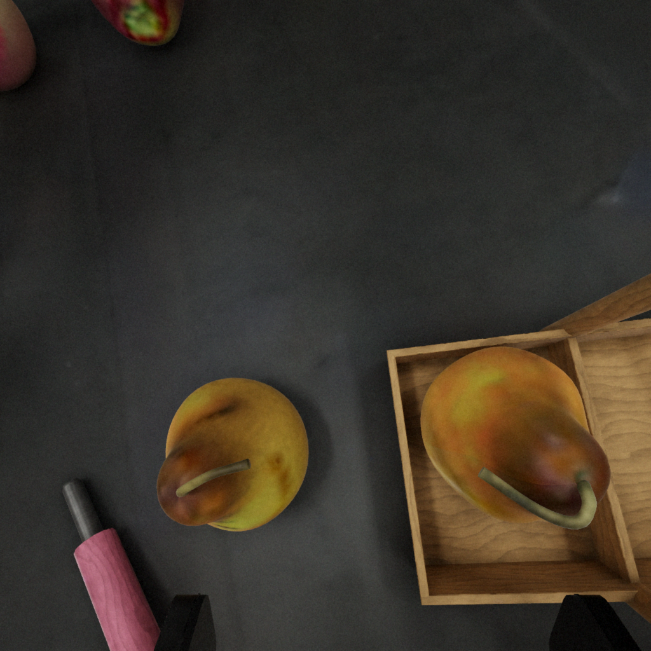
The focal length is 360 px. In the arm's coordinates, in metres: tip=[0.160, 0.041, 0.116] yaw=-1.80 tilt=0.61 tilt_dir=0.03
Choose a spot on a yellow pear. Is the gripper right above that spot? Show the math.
Yellow pear: at (240, 453)
Spot straight below the gripper: (386, 479)
Error right in the image ≈ -0.062 m
Error up in the image ≈ 0.022 m
Image right, in the arm's axes = (cos(yaw), sin(yaw)) = (cos(-1.80), sin(-1.80)) = (-0.227, -0.974)
Image up, in the arm's axes = (-sin(yaw), cos(yaw)) = (0.974, -0.227)
Move = error right * image right + error up * image up = -0.062 * (-0.227, -0.974) + 0.022 * (0.974, -0.227) = (0.036, 0.055) m
New position = tip + move = (0.160, 0.041) + (0.036, 0.055) = (0.196, 0.096) m
Length of the move = sqrt(0.036^2 + 0.055^2) = 0.066 m
Lined up (within 0.02 m)? 0.066 >= 0.02, so no
